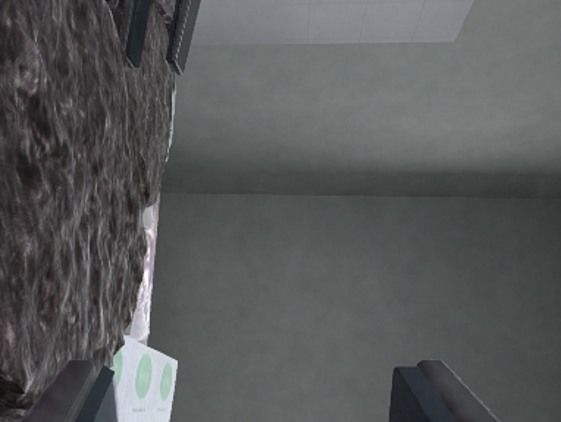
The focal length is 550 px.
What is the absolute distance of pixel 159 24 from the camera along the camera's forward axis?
1.763 feet

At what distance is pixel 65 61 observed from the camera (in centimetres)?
21.4

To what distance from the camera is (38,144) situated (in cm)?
18.9

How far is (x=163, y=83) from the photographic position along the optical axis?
0.550 meters

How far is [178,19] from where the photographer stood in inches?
12.83

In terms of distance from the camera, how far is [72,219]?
0.213 meters

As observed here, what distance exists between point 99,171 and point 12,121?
7.6cm

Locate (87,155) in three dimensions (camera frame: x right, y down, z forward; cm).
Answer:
(-8.4, -2.4, 23.4)

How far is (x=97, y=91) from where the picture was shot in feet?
0.811

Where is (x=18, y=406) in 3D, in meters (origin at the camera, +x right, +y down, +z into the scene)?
(-0.086, 0.064, 0.168)

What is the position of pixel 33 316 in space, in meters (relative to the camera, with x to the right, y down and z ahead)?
(-0.084, 0.036, 0.177)

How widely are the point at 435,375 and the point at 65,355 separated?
0.551 feet

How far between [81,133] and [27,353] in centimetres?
9.9

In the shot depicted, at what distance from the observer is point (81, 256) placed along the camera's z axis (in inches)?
8.65

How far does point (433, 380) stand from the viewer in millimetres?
67

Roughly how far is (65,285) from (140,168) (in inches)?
4.99
